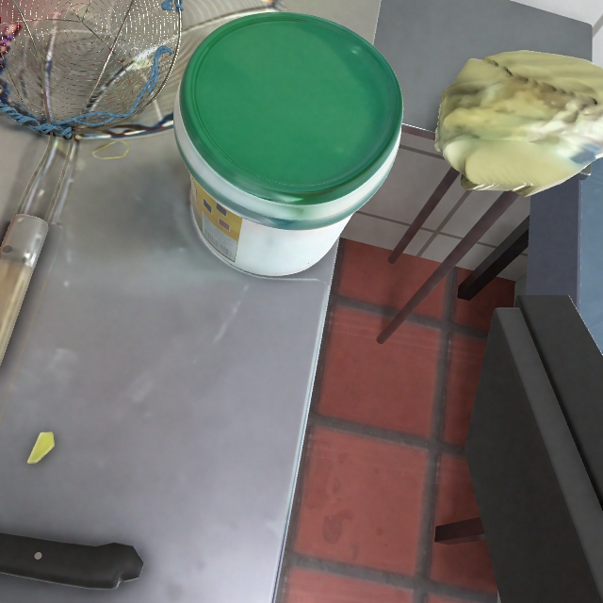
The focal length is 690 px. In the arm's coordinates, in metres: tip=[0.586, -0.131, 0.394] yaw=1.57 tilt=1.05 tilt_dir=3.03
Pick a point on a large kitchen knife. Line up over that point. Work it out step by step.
Large kitchen knife: at (81, 566)
Spot straight below the gripper: (171, 544)
Error right in the picture ≈ -0.056 m
Error up in the picture ≈ -0.015 m
Picture right, in the arm's axes = (cos(yaw), sin(yaw)) = (cos(1.57), sin(1.57)) = (0.001, 1.000)
Picture up, in the arm's axes = (-sin(yaw), cos(yaw)) = (-1.000, 0.001)
Move = error right * picture right + error up * picture up = -0.056 * (0.001, 1.000) + (-0.015) * (-1.000, 0.001) = (0.015, -0.056) m
Target = tip + move = (0.586, -0.131) + (0.015, -0.056) = (0.601, -0.187) m
Length of the move = sqrt(0.015^2 + (-0.056)^2) = 0.058 m
Lined up to begin with (within 0.02 m)? 0.058 >= 0.02, so no
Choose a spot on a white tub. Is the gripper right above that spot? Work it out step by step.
White tub: at (231, 226)
Spot straight below the gripper: (171, 544)
Error right in the picture ≈ 0.026 m
Error up in the picture ≈ 0.213 m
Picture right, in the arm's axes = (cos(yaw), sin(yaw)) = (cos(1.57), sin(1.57)) = (0.001, 1.000)
Picture up, in the arm's axes = (-sin(yaw), cos(yaw)) = (-1.000, 0.001)
Move = error right * picture right + error up * picture up = 0.026 * (0.001, 1.000) + 0.213 * (-1.000, 0.001) = (-0.213, 0.026) m
Target = tip + move = (0.586, -0.131) + (-0.213, 0.026) = (0.373, -0.105) m
Length of the move = sqrt((-0.213)^2 + 0.026^2) = 0.215 m
Lined up (within 0.02 m)? 0.215 >= 0.02, so no
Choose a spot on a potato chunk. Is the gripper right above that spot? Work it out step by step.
Potato chunk: at (45, 441)
Spot straight below the gripper: (171, 544)
Error right in the picture ≈ -0.090 m
Error up in the picture ≈ 0.066 m
Picture right, in the arm's axes = (cos(yaw), sin(yaw)) = (cos(1.57), sin(1.57)) = (0.001, 1.000)
Picture up, in the arm's axes = (-sin(yaw), cos(yaw)) = (-1.000, 0.001)
Move = error right * picture right + error up * picture up = -0.090 * (0.001, 1.000) + 0.066 * (-1.000, 0.001) = (-0.066, -0.090) m
Target = tip + move = (0.586, -0.131) + (-0.066, -0.090) = (0.520, -0.221) m
Length of the move = sqrt((-0.066)^2 + (-0.090)^2) = 0.112 m
Lined up (within 0.02 m)? 0.112 >= 0.02, so no
